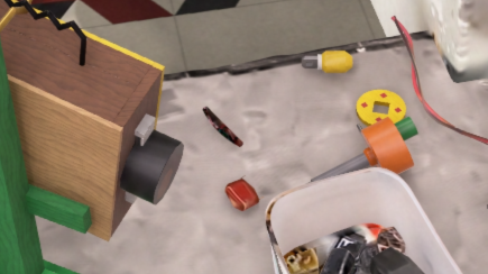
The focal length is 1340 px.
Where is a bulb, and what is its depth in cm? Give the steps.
Pixel: (333, 57)
Opposite edges: (301, 61), (352, 61)
Size in pixels = 352 - 301 = 51 px
Real size ~ 4.6 cm
Distance = focal length * real size / size in pixels = 1340 * 4.6 / 51 = 120.9 cm
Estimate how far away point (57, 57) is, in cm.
90.2
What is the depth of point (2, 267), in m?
0.988
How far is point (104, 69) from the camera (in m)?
0.900
